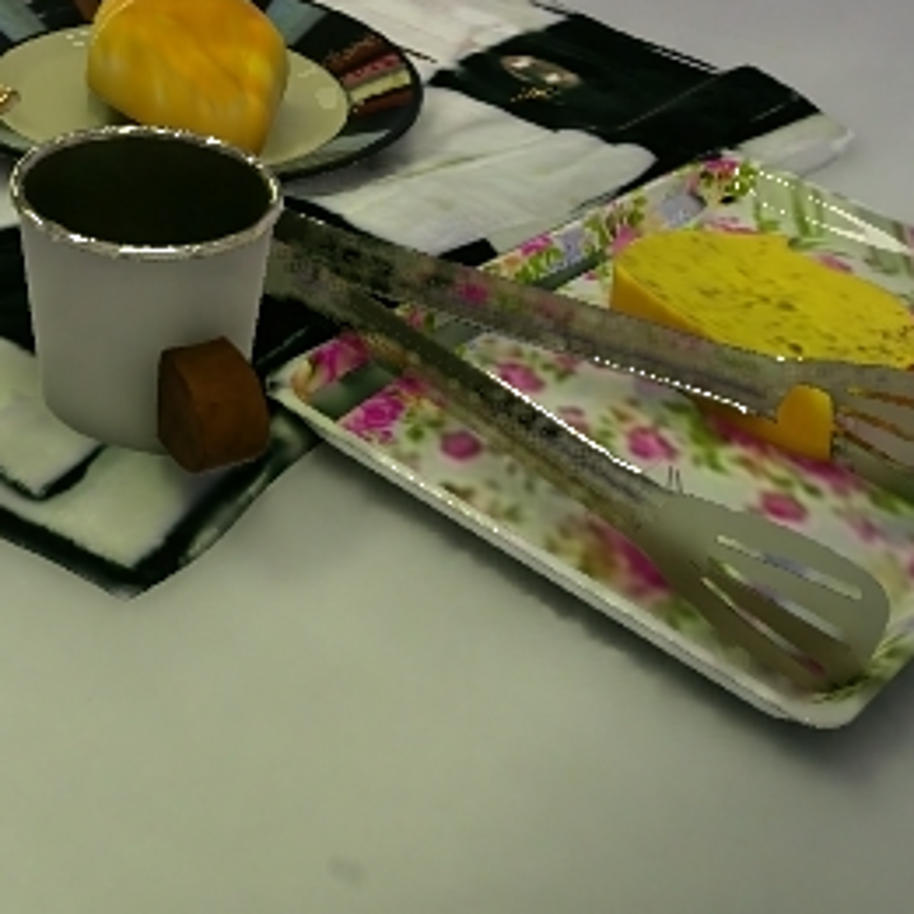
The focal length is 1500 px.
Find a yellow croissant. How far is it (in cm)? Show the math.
Location: (194, 71)
Edge pixels: (91, 32), (287, 85)
Span in pixels = sqrt((287 - 91)^2 + (85 - 32)^2) = 203 px
Physical span: about 8.8 cm
Distance from the camera = focal length * physical span / span in pixels = 1500 * 8.8 / 203 = 65.0 cm
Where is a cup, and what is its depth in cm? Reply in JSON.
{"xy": [152, 299], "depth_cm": 42.0}
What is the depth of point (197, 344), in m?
0.436
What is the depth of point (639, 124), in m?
0.683
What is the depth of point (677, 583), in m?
0.441
